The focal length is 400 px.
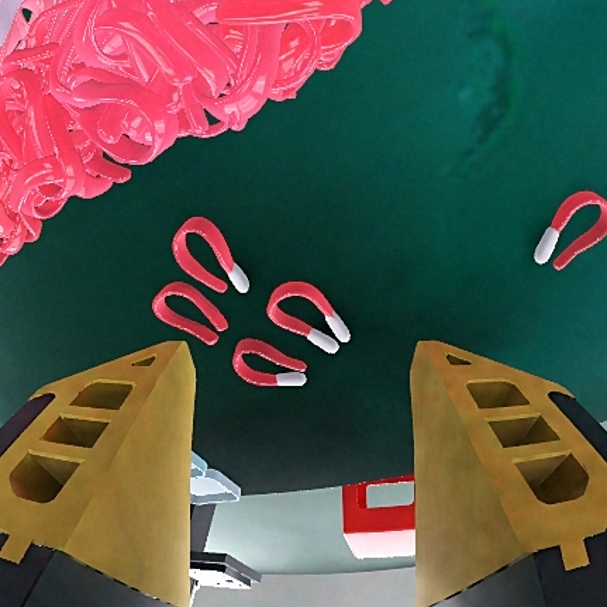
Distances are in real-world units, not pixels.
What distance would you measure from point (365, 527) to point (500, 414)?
110.1 centimetres

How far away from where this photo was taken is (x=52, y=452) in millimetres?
51

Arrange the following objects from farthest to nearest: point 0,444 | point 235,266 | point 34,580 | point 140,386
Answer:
point 235,266 → point 140,386 → point 0,444 → point 34,580

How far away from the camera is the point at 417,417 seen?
9.0 centimetres

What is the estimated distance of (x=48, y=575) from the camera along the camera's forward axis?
0.03 m

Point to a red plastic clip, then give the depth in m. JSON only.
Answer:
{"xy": [272, 352], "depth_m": 0.188}

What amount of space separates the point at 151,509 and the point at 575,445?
72 millimetres

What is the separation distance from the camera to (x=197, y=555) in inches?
15.30

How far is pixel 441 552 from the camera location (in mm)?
62

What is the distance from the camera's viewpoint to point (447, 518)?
0.201 feet

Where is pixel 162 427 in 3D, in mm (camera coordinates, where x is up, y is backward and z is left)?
(-24, -74, 28)

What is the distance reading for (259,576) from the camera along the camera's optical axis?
0.41 meters

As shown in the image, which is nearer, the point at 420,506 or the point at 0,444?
the point at 0,444

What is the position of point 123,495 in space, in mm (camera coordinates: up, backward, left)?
(-29, -53, 28)

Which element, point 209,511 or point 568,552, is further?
point 209,511

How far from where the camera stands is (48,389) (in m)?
0.07

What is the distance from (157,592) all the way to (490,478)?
0.06 m
